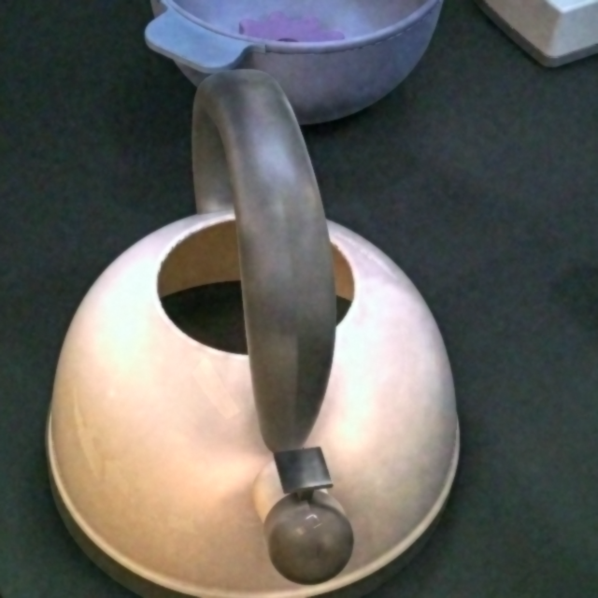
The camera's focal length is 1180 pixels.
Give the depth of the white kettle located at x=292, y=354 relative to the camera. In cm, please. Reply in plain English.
Maybe 26 cm.
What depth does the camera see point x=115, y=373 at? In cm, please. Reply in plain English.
The camera is 31 cm from point x=115, y=373.
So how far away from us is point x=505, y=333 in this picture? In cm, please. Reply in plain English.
40 cm from the camera.
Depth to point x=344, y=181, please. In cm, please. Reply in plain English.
Close to 46 cm.
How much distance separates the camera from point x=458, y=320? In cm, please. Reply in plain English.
The camera is 41 cm from point x=458, y=320.
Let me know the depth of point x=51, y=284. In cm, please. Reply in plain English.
41 cm.
